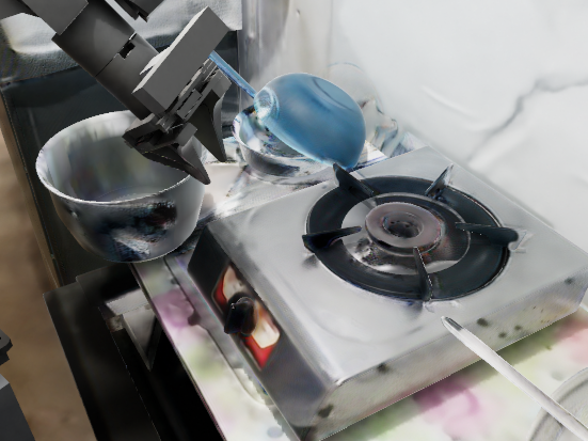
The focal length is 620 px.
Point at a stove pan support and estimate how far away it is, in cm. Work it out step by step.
Pixel: (482, 233)
Edges: (331, 189), (499, 273)
Span in the image = sqrt((499 - 331)^2 + (273 - 189)^2) = 188 px
True span: about 21.6 cm
Depth = focal length * true span / span in the image = 620 * 21.6 / 188 = 71.2 cm
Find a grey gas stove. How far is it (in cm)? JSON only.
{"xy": [364, 366], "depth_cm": 56.0}
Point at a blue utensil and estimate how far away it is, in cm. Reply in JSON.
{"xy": [298, 115], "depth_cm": 88.6}
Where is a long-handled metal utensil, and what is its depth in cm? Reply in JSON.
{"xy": [463, 335], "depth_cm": 50.7}
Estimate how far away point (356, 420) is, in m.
0.601
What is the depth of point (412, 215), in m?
0.710
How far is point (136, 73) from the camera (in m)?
0.544
